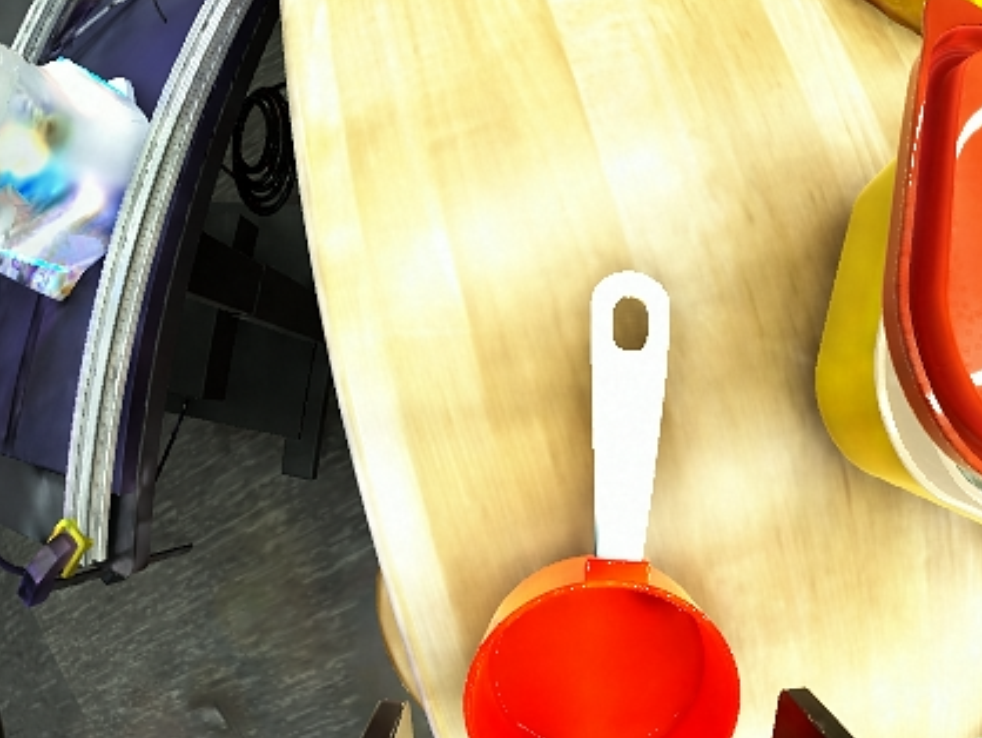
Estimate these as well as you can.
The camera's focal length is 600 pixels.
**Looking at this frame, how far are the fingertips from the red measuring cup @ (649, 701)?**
4.2 cm

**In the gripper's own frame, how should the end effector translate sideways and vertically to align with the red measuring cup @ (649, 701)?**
2.0 cm to the right; 1.4 cm down

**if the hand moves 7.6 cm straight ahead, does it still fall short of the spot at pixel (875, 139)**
no

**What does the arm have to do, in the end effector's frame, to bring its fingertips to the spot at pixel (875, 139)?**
10.4 cm to the right; 17.5 cm up; 3.7 cm forward

